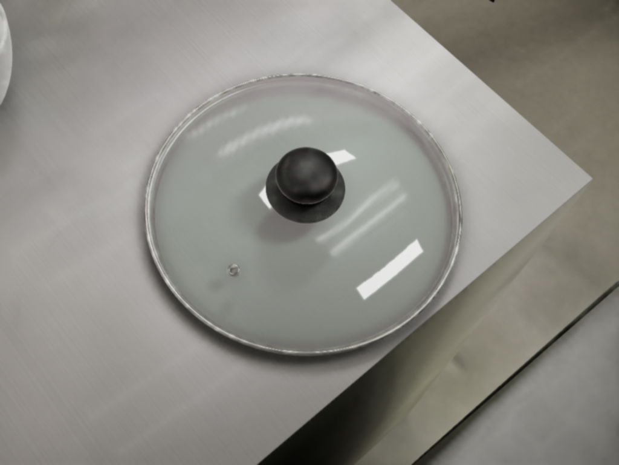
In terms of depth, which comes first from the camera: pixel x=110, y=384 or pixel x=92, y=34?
Pixel x=110, y=384.

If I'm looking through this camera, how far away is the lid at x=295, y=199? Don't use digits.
Twenty-one inches.

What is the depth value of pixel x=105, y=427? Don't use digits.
Twenty inches.

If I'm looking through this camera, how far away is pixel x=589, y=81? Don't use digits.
Seventy-two inches.

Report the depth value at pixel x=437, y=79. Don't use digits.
Twenty-five inches.

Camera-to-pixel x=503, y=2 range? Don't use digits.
Seventy-six inches.

